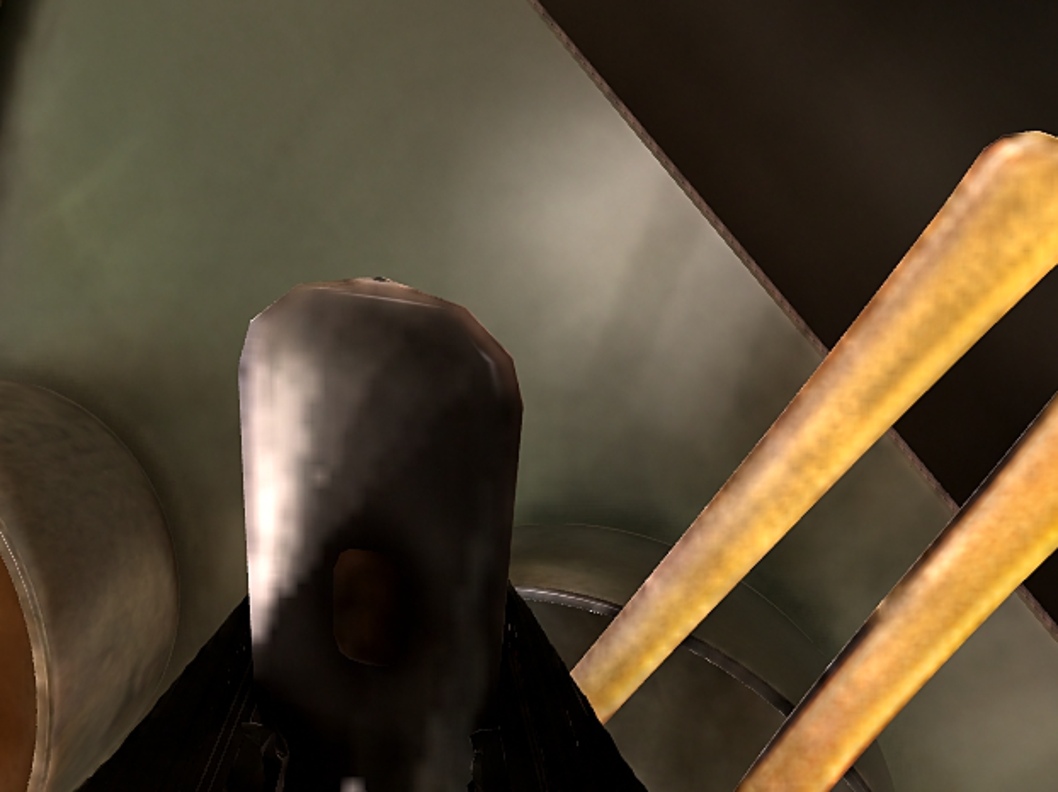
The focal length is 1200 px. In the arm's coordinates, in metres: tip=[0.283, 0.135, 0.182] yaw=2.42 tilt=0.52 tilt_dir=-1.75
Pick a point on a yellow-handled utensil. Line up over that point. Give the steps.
Yellow-handled utensil: pixel (997, 231)
Spot straight below the gripper: (665, 341)
Offset right in the image: about 0.060 m
Offset up in the image: about 0.034 m
Image right, in the arm's axes = (cos(yaw), sin(yaw)) = (cos(2.42), sin(2.42)) = (-0.751, 0.661)
Image up, in the arm's axes = (-sin(yaw), cos(yaw)) = (-0.661, -0.751)
Move = offset right * image right + offset up * image up = 0.060 * (-0.751, 0.661) + 0.034 * (-0.661, -0.751) = (-0.068, 0.014) m
New position = tip + move = (0.283, 0.135) + (-0.068, 0.014) = (0.215, 0.149) m
Length of the move = sqrt((-0.068)^2 + 0.014^2) = 0.069 m
Already lined up (within 0.02 m)? 0.069 >= 0.02, so no
